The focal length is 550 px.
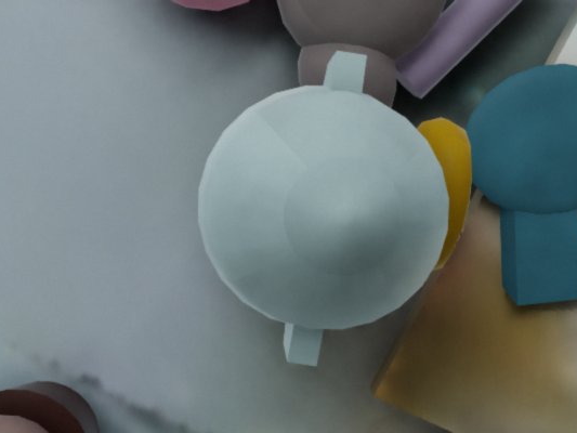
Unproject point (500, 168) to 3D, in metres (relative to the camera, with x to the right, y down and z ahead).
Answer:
(0.044, -0.010, 0.117)

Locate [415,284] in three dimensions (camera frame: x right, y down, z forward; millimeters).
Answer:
(15, 8, 68)

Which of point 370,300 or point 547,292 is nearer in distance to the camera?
point 370,300

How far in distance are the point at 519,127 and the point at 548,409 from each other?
0.062m

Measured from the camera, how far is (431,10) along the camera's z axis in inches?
4.27

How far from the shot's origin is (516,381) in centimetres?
12.3

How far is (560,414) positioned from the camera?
4.87 inches

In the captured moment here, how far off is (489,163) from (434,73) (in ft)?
0.073

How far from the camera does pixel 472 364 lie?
12.3cm

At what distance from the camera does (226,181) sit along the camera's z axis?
6.6 cm

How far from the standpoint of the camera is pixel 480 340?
12.3cm

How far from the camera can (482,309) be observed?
0.122 m

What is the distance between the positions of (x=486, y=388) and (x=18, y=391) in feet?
0.328

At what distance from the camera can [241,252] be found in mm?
64

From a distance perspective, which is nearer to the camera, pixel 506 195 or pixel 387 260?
pixel 387 260

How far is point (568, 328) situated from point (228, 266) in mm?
90

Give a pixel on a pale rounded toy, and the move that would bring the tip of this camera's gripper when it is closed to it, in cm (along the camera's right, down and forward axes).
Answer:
(318, 232), offset (0.5, 0.4, -2.8)

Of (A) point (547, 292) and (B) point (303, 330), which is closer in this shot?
(B) point (303, 330)
